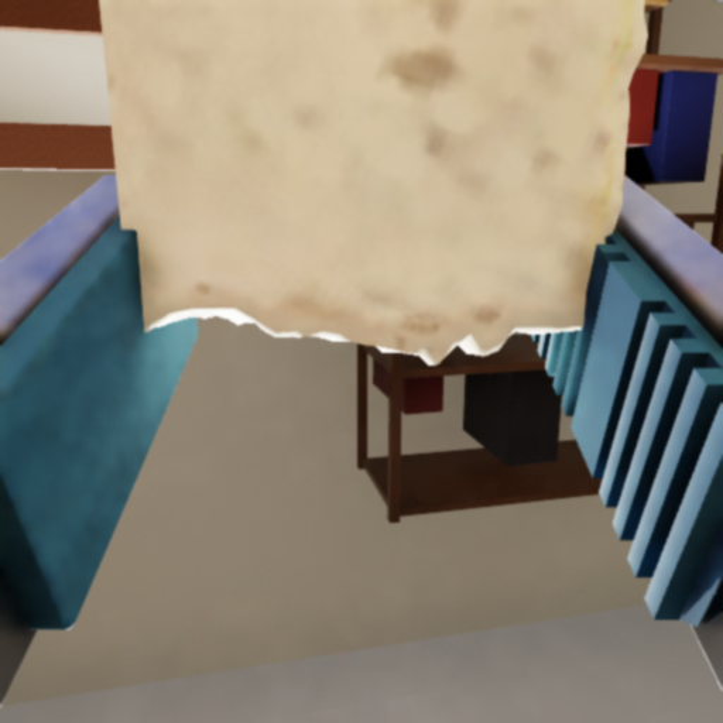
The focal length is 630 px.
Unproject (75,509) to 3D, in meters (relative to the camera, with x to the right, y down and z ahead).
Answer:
(-0.023, 0.012, 0.050)

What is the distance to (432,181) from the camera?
0.206 feet

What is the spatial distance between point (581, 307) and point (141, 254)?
1.79 inches

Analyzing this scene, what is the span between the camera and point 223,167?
62 mm

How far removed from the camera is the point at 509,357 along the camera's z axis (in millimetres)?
1887

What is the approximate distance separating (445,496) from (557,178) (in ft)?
6.322

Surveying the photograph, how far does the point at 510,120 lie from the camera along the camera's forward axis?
6.2 cm

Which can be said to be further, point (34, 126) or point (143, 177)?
point (34, 126)

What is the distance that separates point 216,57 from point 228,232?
0.016m

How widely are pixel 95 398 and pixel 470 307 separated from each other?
3.7 cm

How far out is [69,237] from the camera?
60 mm

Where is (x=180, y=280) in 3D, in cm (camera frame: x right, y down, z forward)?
(-1.9, -0.8, 6.5)

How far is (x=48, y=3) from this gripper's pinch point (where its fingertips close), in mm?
980

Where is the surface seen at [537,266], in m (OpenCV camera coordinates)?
(0.018, -0.010, 0.065)

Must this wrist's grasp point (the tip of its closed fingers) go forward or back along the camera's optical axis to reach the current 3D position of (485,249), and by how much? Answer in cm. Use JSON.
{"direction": "back", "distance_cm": 1.8}

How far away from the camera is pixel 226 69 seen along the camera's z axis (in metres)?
0.061

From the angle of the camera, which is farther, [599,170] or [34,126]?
[34,126]

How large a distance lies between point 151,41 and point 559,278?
4.6cm

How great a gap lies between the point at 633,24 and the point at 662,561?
49 mm

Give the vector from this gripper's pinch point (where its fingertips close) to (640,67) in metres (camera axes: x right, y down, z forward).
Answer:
(0.771, -0.801, 1.662)

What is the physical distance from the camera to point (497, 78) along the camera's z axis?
61 millimetres

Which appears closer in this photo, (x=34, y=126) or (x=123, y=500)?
(x=123, y=500)

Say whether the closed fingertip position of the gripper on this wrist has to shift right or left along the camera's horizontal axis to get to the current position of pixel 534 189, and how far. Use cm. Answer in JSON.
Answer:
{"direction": "right", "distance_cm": 1.7}

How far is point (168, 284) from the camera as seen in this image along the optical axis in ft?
0.213

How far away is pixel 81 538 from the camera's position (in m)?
0.051
